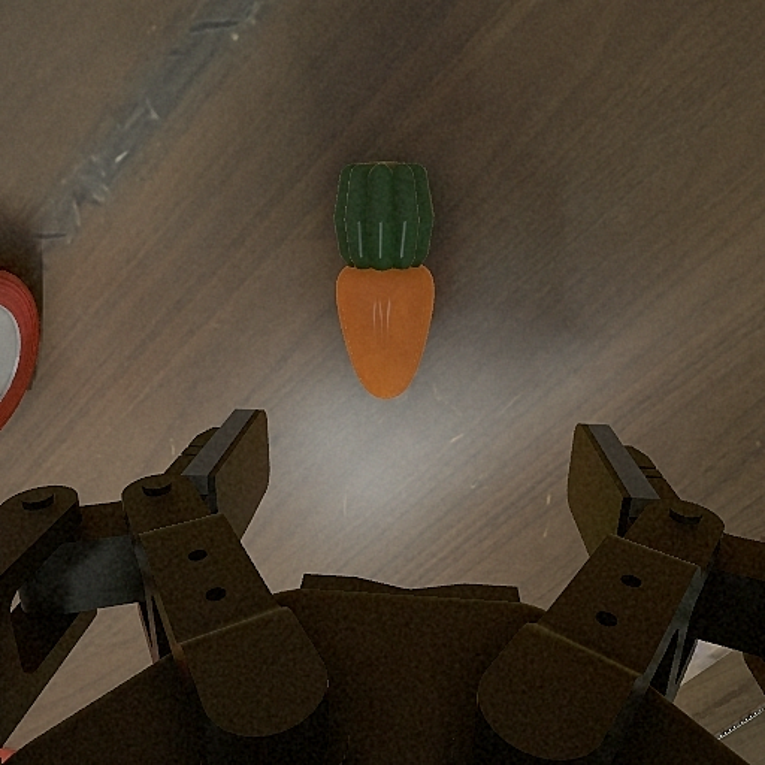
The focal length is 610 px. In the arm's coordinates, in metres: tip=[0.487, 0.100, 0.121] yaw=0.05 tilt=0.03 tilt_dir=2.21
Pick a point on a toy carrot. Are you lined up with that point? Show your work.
Toy carrot: pixel (396, 330)
Spot straight below the gripper: (427, 333)
Error right in the image ≈ -0.012 m
Error up in the image ≈ 0.009 m
Image right, in the arm's axes = (cos(yaw), sin(yaw)) = (cos(0.05), sin(0.05)) = (0.999, 0.050)
Image up, in the arm's axes = (-sin(yaw), cos(yaw)) = (-0.050, 0.999)
Move = error right × image right + error up × image up = -0.012 × (0.999, 0.050) + 0.009 × (-0.050, 0.999) = (-0.012, 0.008) m
New position = tip + move = (0.487, 0.100) + (-0.012, 0.008) = (0.475, 0.108) m
Length of the move = √((-0.012)² + 0.008²) = 0.014 m
Lined up (within 0.02 m)? 0.014 < 0.02, so yes
